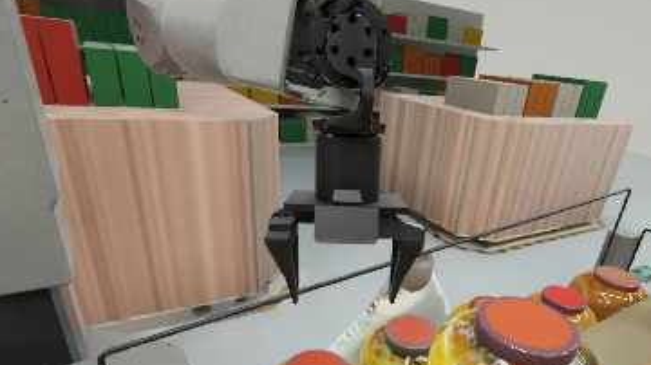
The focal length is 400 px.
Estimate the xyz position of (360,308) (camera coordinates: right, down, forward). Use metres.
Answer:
(0.200, 0.650, 1.907)

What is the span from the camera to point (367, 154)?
1.098ft

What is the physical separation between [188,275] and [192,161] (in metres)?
0.485

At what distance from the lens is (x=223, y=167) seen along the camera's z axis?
5.629 feet

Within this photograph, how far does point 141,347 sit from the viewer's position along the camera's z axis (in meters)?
1.047

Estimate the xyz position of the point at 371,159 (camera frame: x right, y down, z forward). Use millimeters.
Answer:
(44, -12, 338)

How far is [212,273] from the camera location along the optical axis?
5.936ft

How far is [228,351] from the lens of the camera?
1604 millimetres

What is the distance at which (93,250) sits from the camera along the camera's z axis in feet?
5.263

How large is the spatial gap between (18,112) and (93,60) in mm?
1240

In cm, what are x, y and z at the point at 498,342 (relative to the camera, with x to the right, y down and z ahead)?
(11.8, 10.9, 23.8)

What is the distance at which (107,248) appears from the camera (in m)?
1.622

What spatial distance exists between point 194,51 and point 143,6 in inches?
6.67

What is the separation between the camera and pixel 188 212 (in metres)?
1.706

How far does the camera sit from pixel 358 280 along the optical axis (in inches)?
85.19
